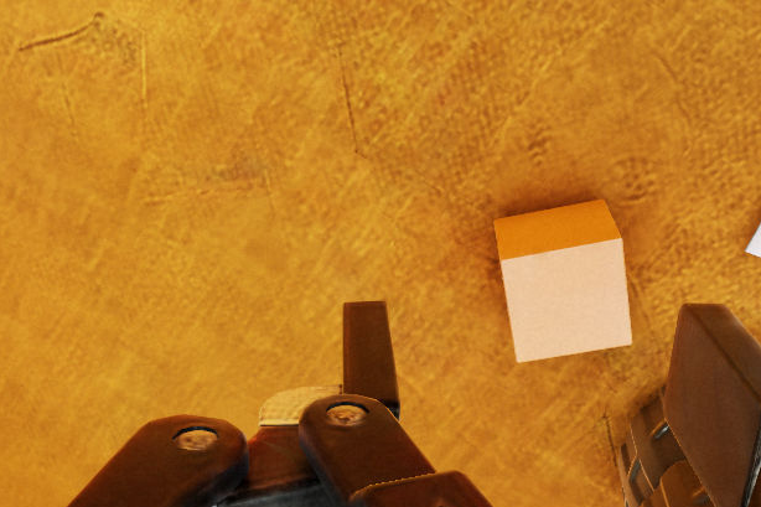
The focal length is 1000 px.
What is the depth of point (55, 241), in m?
0.245
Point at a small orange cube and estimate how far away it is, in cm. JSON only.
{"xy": [574, 242], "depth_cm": 21.0}
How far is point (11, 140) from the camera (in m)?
0.233
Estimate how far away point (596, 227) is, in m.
0.214
